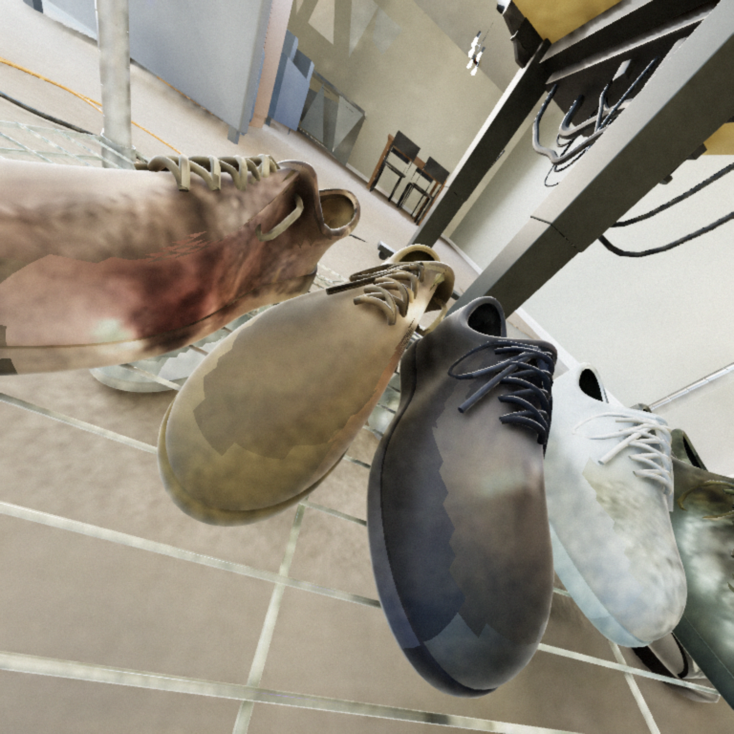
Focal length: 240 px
Quick one: the pinkish-brown shoe at (65, 246) or pixel (161, 250), which is farther out from the camera? pixel (161, 250)
Need depth of the dark shoe at (458, 616) from the camera. Give it in centimetres. 8.4
How much further from the lens than the wire shoe rack at (9, 658) is pixel (334, 583)? Give it in centimetres. 16.8
How do pixel (218, 677) and pixel (184, 482) compare, which is closer to the camera? pixel (184, 482)
